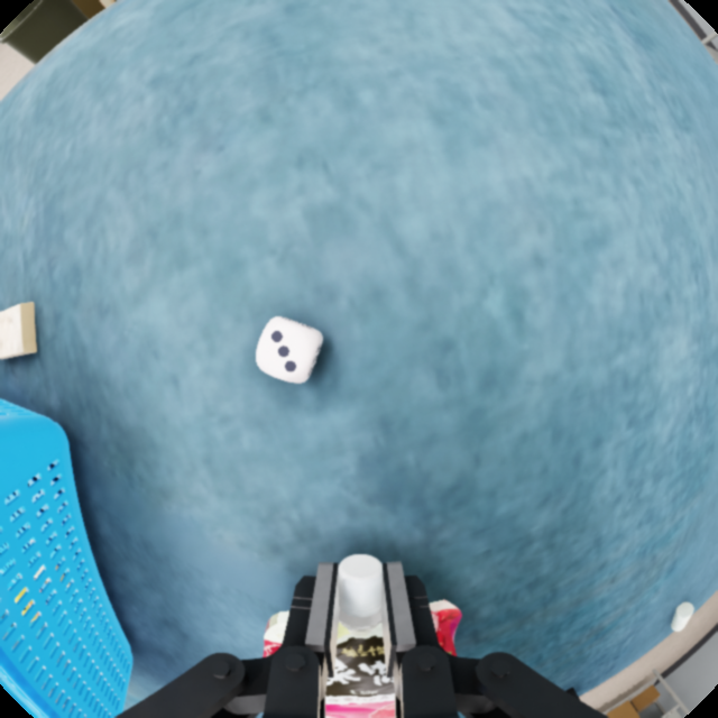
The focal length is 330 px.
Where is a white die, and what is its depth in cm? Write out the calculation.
Location: (292, 361)
Endpoints: (277, 377), (298, 322)
Size in pixels = sqrt((298 - 277)**2 + (377 - 322)**2) = 59 px
Actual size ~ 1.8 cm
Distance from the camera = focal length * actual size / size in pixels = 330 * 1.8 / 59 = 10.1 cm
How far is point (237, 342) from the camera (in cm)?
11.6
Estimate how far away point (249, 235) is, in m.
0.113
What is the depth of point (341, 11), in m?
0.101
